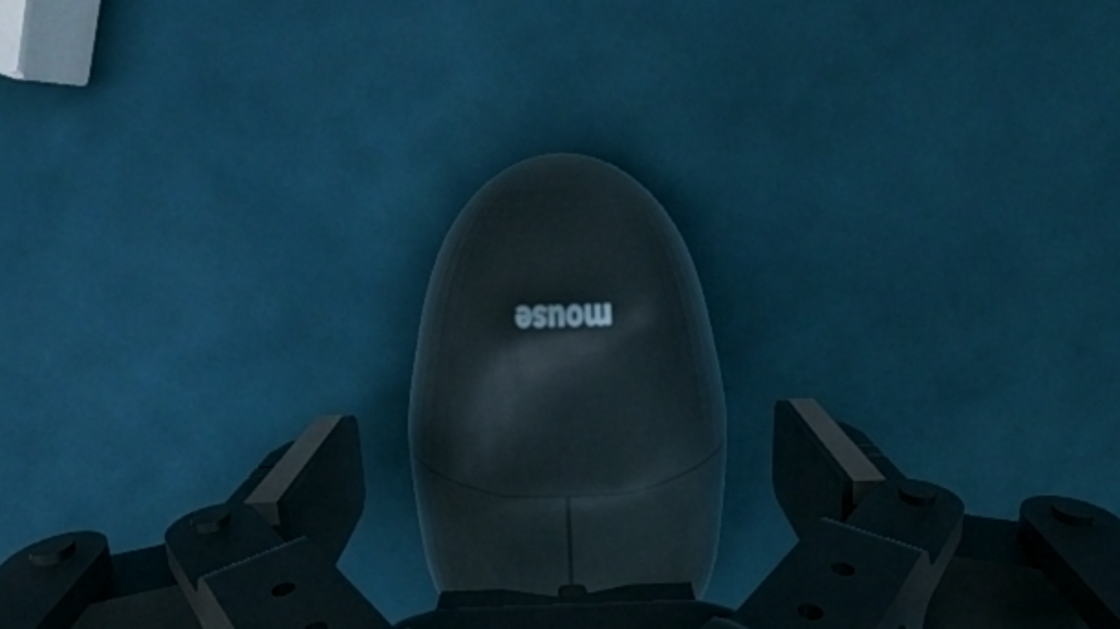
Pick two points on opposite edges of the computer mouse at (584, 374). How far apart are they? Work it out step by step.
Physical size ≈ 5.9 cm
Edge pixels: (413, 371), (720, 378)
Size in the image = √((720 - 413)² + (378 - 371)²) = 307 px
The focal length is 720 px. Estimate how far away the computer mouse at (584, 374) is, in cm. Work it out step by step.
Distance = focal length × physical size / size in the image = 720 × 5.9 / 307 = 13.8 cm
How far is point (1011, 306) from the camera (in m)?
0.163
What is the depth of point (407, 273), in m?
0.160
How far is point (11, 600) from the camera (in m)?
0.087
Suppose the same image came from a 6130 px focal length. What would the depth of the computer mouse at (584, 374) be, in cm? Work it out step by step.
Distance = focal length × physical size / size in the image = 6130 × 5.9 / 307 = 117.8 cm
